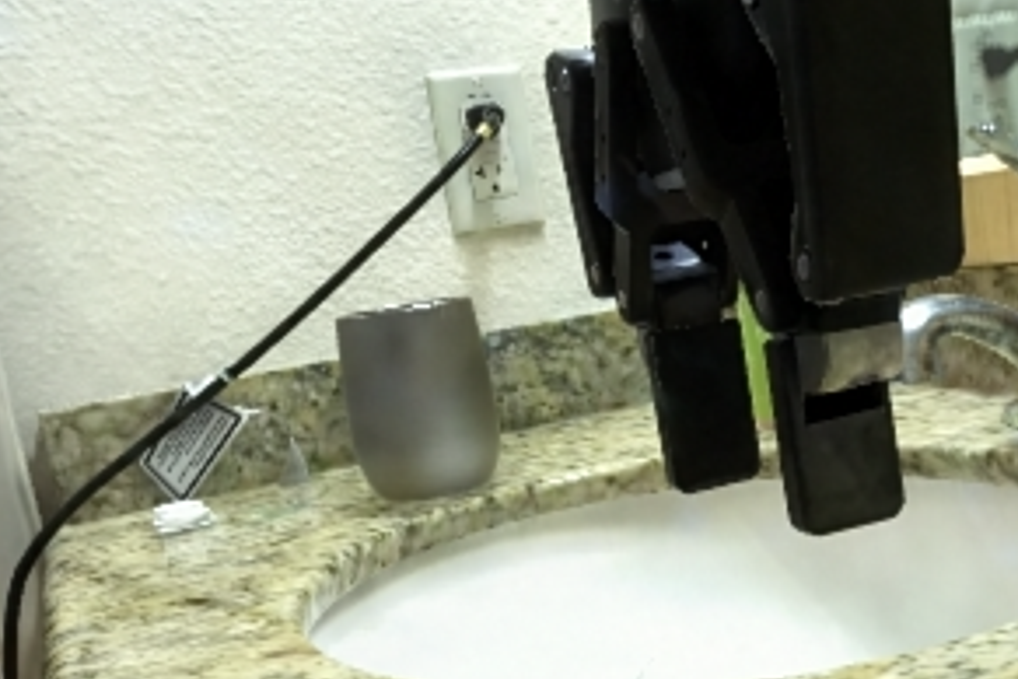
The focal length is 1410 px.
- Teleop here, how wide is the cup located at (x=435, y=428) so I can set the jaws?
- ~3.3 inches
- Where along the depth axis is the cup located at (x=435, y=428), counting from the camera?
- ~31.0 inches
